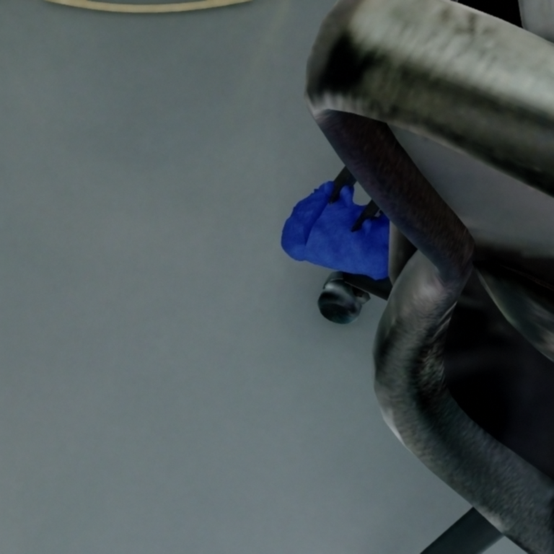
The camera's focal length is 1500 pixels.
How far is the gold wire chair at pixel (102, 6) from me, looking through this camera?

It's 1.989 m away.

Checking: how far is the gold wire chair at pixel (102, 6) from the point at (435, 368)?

About 1.036 m, straight-line.

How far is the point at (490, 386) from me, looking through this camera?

It's roughly 1.109 m from the lens.

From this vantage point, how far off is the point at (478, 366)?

Estimated at 1.105 m.

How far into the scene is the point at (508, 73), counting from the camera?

Roughly 0.611 m from the viewpoint.

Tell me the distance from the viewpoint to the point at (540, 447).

That's 1.120 m.

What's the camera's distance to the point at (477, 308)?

It's roughly 1.067 m from the lens.

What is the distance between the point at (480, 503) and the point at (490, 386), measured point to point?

That's roughly 0.093 m.

